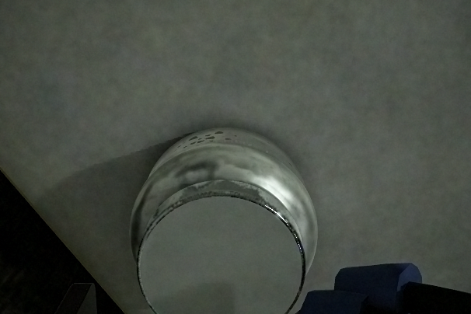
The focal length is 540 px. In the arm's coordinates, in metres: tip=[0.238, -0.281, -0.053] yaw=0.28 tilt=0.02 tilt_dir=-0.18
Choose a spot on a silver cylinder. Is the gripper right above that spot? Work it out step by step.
Silver cylinder: pixel (241, 268)
Where the gripper would land: (235, 259)
Offset right in the image: about 0.002 m
Offset up in the image: about -0.003 m
Image right, in the arm's axes = (cos(yaw), sin(yaw)) = (cos(0.28), sin(0.28)) = (0.961, 0.276)
Image up, in the arm's axes = (-sin(yaw), cos(yaw)) = (-0.276, 0.961)
Move = offset right * image right + offset up * image up = 0.002 * (0.961, 0.276) + (-0.003) * (-0.276, 0.961) = (0.003, -0.002) m
Target = tip + move = (0.238, -0.281) + (0.003, -0.002) = (0.241, -0.283) m
Distance to move = sqrt(0.003^2 + (-0.002)^2) = 0.004 m
Lined up (within 0.02 m)? 0.004 < 0.02, so yes
